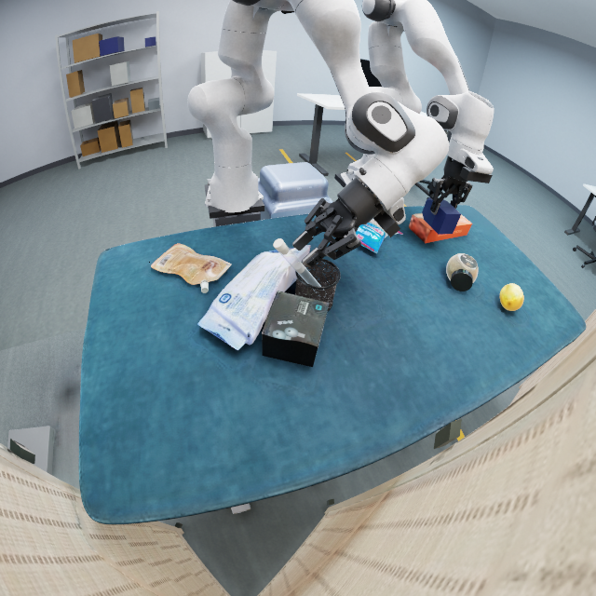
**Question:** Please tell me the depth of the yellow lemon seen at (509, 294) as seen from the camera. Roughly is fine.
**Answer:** 0.66 m

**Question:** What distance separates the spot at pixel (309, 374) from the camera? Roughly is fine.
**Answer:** 0.54 m

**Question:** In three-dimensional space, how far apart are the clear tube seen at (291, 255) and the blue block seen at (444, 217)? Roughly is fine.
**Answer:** 0.46 m

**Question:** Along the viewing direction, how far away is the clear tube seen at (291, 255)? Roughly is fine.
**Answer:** 0.54 m

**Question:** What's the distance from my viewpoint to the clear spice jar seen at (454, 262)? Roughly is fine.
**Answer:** 0.72 m

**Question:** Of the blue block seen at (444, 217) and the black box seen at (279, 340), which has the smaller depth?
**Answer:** The black box

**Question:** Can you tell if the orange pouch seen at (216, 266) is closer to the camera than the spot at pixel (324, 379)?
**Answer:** Nope

